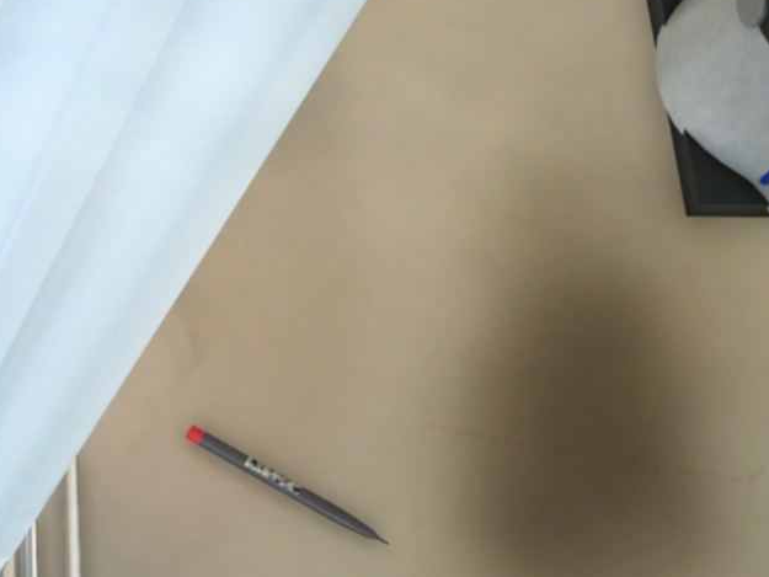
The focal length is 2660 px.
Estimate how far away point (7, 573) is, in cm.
141.7
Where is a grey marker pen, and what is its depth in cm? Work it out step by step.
Pixel: (261, 473)
Edge pixels: (188, 430), (388, 544)
Apparent span = sqrt((388 - 188)**2 + (544 - 430)**2) = 230 px
Physical span ~ 12.8 cm
Depth = focal length * physical span / apparent span = 2660 * 12.8 / 230 = 148.0 cm
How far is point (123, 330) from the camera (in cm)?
84.8
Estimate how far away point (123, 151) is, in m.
0.732
